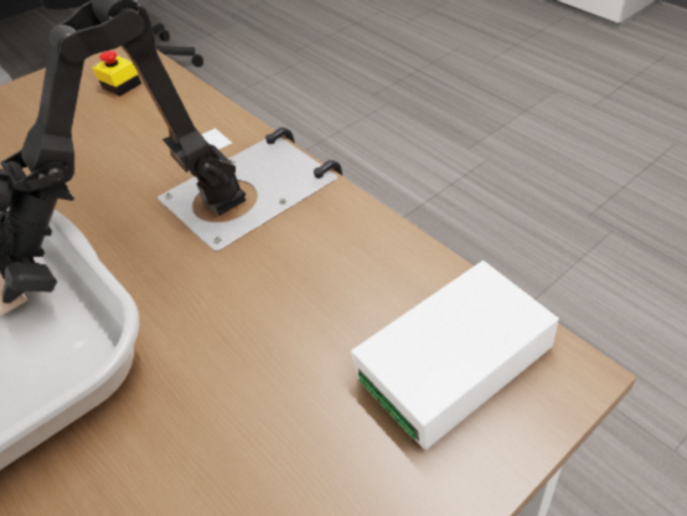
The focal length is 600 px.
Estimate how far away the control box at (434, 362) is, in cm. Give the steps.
Physical size ≈ 27.2 cm
Opposite edges: (382, 405), (523, 290)
Size in the image = √((523 − 382)² + (405 − 290)²) = 182 px
Depth = focal length × physical size / size in the image = 600 × 27.2 / 182 = 89.7 cm
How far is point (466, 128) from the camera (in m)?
2.568
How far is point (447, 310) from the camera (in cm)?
88.8
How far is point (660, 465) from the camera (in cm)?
157.4
